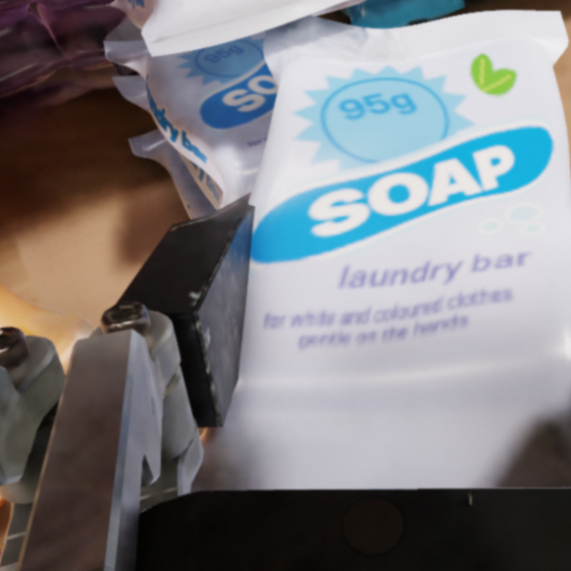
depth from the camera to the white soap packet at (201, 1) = 147mm
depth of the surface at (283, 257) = 105mm
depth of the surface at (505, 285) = 98mm
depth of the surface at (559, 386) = 91mm
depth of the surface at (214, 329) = 85mm
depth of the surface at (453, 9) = 342mm
